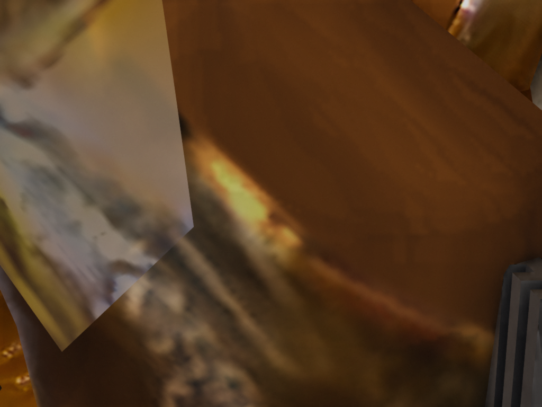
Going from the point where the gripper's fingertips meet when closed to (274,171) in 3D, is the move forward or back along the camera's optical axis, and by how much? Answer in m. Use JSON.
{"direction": "back", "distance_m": 0.016}

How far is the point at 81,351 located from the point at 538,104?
21.1cm

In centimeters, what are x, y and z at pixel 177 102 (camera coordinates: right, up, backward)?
(-0.7, 0.8, -5.2)

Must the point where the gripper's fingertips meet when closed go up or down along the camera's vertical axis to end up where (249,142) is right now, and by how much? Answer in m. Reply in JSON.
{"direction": "up", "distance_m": 0.021}

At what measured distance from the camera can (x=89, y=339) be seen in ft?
0.220

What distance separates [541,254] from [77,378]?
0.163 ft

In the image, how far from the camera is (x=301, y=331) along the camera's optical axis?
61 millimetres

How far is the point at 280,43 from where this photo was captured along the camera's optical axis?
1.97 inches

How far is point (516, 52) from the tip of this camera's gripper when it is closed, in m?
0.174

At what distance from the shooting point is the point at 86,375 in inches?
2.76

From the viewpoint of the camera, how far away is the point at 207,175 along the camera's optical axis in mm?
54

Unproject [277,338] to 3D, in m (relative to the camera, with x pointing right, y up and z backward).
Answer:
(0.001, -0.013, -0.061)

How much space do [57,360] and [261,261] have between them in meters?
0.029

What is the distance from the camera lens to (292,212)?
0.056m

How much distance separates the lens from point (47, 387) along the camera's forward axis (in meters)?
0.075

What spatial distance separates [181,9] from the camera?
1.93 inches

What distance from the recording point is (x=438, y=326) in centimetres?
6.1

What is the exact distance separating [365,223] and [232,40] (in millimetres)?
19

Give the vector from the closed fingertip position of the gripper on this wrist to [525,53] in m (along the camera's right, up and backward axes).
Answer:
(0.086, 0.065, -0.141)

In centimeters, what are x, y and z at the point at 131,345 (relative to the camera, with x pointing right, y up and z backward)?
(-1.4, -1.4, -6.5)
